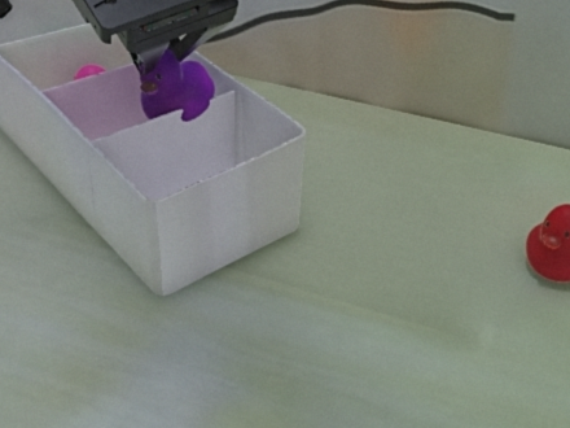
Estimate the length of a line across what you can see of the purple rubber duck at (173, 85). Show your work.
Physical span ~ 4.9 cm
Edges: (141, 83), (214, 88)
Span in the image = sqrt((214 - 141)**2 + (88 - 83)**2) = 73 px
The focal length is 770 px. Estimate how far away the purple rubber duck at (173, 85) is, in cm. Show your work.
Depth = focal length * physical span / span in the image = 770 * 4.9 / 73 = 51.7 cm
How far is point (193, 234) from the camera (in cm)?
45.2
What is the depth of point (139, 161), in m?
0.495
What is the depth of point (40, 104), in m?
0.500
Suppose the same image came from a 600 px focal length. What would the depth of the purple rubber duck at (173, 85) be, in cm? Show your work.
Depth = focal length * physical span / span in the image = 600 * 4.9 / 73 = 40.3 cm
